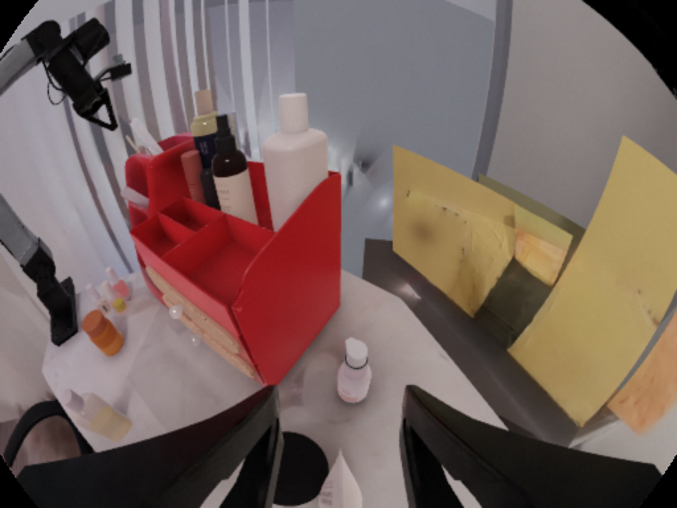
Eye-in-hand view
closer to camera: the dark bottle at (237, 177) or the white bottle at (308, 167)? The white bottle
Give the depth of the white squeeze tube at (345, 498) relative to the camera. 112 mm
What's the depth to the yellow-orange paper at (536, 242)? 409 mm
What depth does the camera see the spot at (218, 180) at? 274 mm
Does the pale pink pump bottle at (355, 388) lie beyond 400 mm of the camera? Nope
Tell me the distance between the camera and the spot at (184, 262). 266 mm
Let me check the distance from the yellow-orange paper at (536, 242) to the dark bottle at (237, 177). 500 mm
